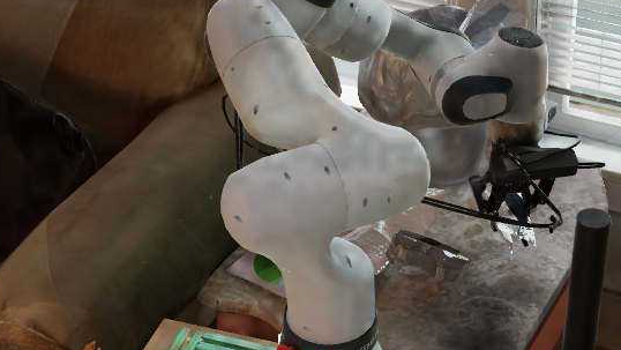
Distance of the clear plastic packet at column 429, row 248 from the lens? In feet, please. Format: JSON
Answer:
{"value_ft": 7.9}
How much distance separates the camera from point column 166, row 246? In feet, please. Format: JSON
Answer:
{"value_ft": 7.7}
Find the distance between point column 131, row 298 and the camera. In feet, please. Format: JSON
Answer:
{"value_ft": 7.4}
